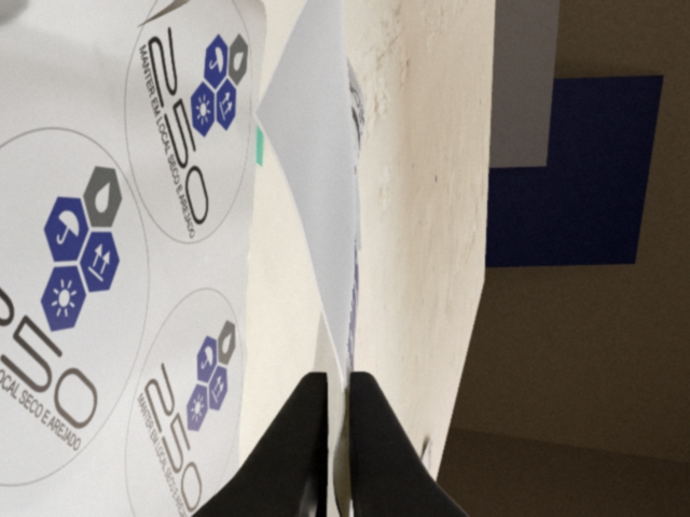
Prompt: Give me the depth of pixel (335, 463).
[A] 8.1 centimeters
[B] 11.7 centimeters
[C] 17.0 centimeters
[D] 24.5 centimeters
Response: A

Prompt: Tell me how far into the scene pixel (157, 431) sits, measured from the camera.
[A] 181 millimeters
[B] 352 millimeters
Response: B

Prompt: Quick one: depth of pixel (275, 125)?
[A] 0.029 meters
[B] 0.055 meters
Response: B

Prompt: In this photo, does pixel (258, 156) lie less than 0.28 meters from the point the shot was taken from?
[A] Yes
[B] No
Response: B

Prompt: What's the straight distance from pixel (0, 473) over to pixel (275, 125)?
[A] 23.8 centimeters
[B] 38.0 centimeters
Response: A

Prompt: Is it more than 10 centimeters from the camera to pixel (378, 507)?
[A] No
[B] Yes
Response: A

